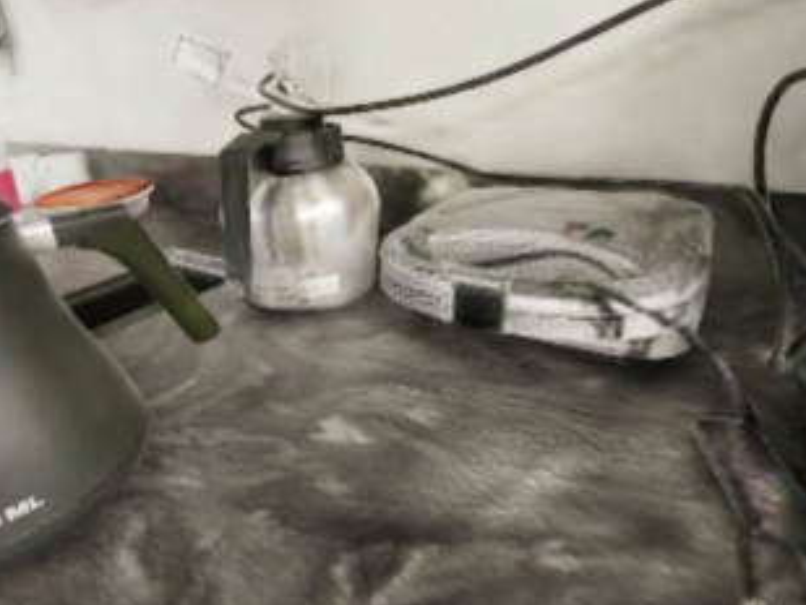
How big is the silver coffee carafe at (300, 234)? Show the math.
True size ≈ 16.2 cm
Edges: (297, 135), (303, 315)
Size in the image = √((303 - 297)² + (315 - 135)²) = 180 px
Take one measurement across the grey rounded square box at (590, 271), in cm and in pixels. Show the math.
True size ≈ 21.8 cm
Edges: (381, 252), (709, 282)
Size in the image = √((709 - 381)² + (282 - 252)²) = 329 px
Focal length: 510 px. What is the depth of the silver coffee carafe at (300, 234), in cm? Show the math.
Distance from the camera = focal length · true size / size in the image = 510 · 16.2 / 180 = 45.9 cm
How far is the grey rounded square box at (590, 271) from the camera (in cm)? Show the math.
Distance from the camera = focal length · true size / size in the image = 510 · 21.8 / 329 = 33.8 cm
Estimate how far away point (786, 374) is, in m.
0.346
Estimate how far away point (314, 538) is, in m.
0.249
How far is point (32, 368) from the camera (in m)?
0.248
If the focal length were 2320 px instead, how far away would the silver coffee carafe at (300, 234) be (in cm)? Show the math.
Distance from the camera = focal length · true size / size in the image = 2320 · 16.2 / 180 = 208.8 cm
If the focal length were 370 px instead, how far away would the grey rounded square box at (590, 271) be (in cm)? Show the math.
Distance from the camera = focal length · true size / size in the image = 370 · 21.8 / 329 = 24.5 cm
